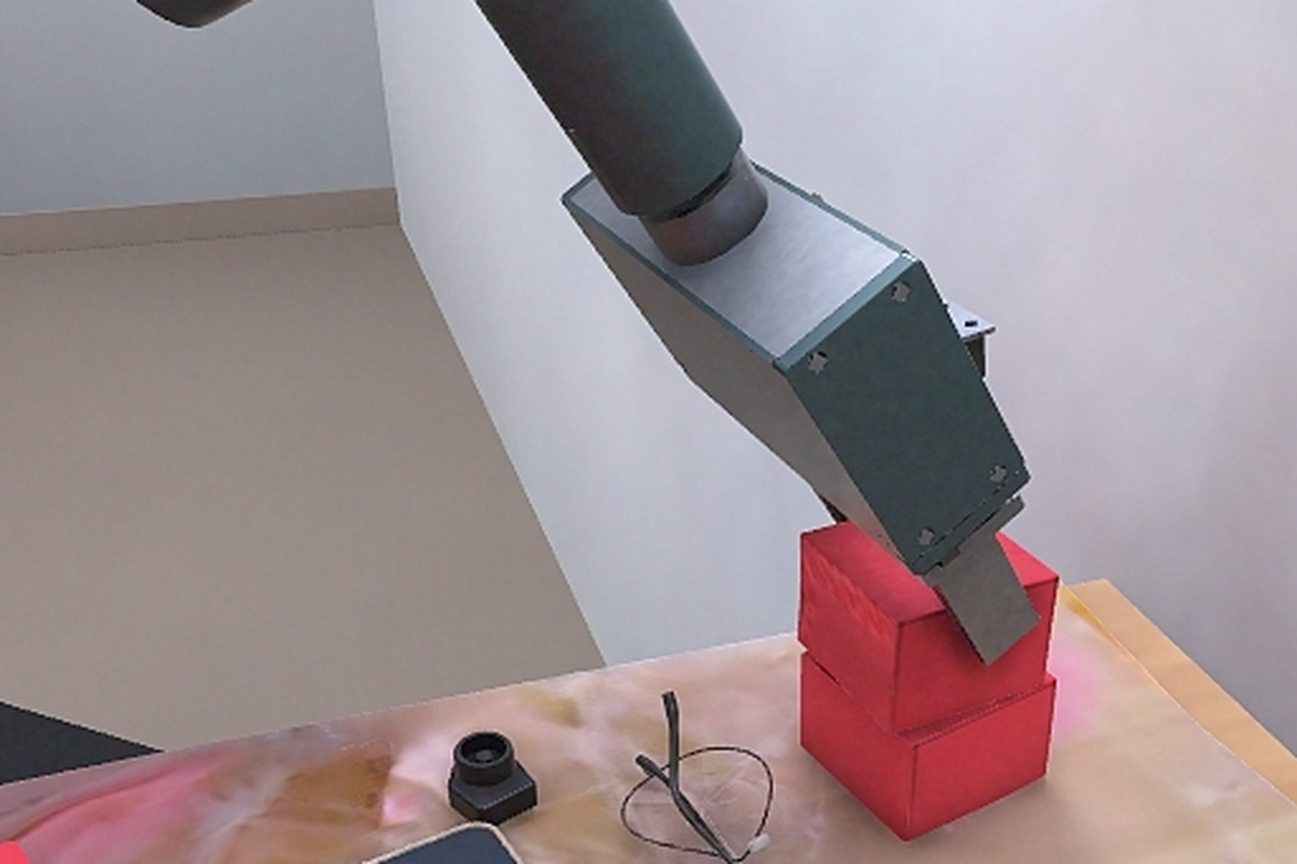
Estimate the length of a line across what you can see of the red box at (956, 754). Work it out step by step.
Physical size ≈ 9.4 cm
Opposite edges: (800, 741), (1048, 762)
Size in the image = sqrt((1048 - 800)^2 + (762 - 741)^2) = 249 px
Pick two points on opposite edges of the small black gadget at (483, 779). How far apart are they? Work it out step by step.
Physical size ≈ 2.9 cm
Opposite edges: (449, 779), (531, 779)
Size in the image = 531 - 449 = 82 px
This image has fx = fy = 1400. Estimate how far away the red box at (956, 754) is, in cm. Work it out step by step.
Depth = focal length * physical size / size in the image = 1400 * 9.4 / 249 = 52.9 cm
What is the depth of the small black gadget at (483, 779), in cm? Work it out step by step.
Depth = focal length * physical size / size in the image = 1400 * 2.9 / 82 = 49.5 cm
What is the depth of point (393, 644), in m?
1.90
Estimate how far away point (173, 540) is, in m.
2.10
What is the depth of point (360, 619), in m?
1.94
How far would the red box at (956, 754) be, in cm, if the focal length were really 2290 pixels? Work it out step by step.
Depth = focal length * physical size / size in the image = 2290 * 9.4 / 249 = 86.4 cm
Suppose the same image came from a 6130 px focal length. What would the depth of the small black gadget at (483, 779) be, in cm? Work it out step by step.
Depth = focal length * physical size / size in the image = 6130 * 2.9 / 82 = 216.8 cm
